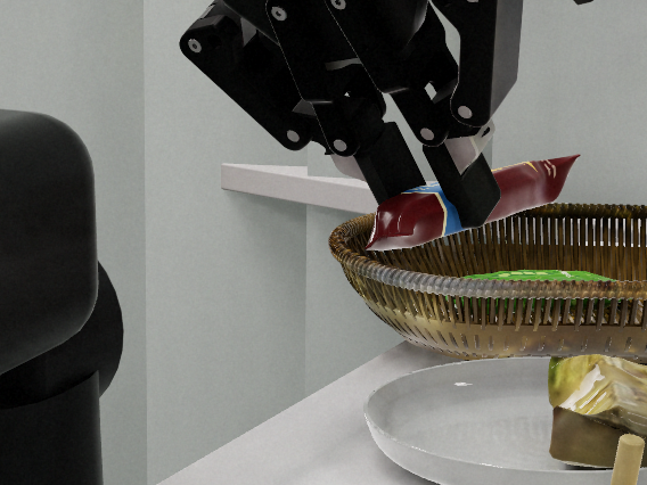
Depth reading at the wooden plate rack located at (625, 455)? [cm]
It's about 65.4 cm away.
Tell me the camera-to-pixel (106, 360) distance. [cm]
Looks like 103.0 cm.
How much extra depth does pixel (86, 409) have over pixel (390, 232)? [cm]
Approximately 39.9 cm.
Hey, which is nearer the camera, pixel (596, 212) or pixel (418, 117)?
That's pixel (418, 117).
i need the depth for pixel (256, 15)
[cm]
It's 61.9 cm away.
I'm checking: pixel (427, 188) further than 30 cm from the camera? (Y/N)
Y
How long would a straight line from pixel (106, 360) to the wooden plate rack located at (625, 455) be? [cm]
Just about 44.3 cm.
